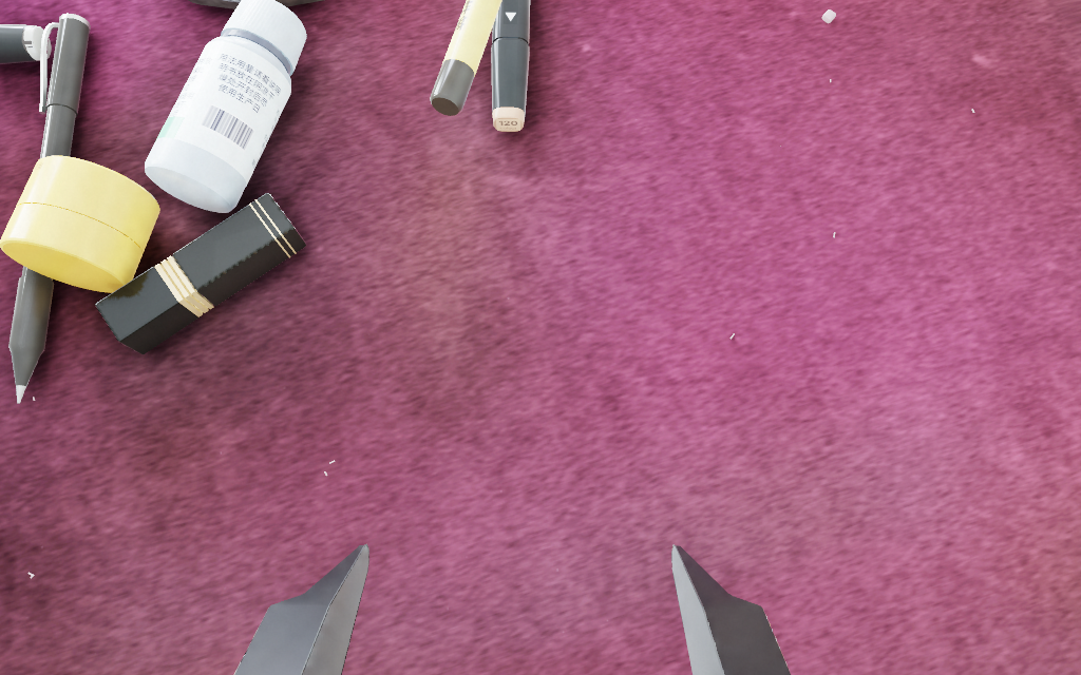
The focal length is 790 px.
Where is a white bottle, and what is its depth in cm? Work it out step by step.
Position in the image: (197, 127)
Endpoints: (182, 200), (263, 39)
Apparent size = √((263 - 182)² + (200 - 39)²) = 180 px
Real size ≈ 6.6 cm
Distance from the camera = focal length · real size / apparent size = 790 · 6.6 / 180 = 29.0 cm
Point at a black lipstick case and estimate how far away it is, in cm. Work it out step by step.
Position in the image: (173, 305)
Endpoints: (112, 333), (189, 282)
Apparent size = √((189 - 112)² + (333 - 282)²) = 92 px
Real size ≈ 3.0 cm
Distance from the camera = focal length · real size / apparent size = 790 · 3.0 / 92 = 25.8 cm
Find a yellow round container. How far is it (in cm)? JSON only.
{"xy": [132, 210], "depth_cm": 27.1}
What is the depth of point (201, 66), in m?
0.283
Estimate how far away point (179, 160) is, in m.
0.270
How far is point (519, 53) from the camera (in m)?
0.305
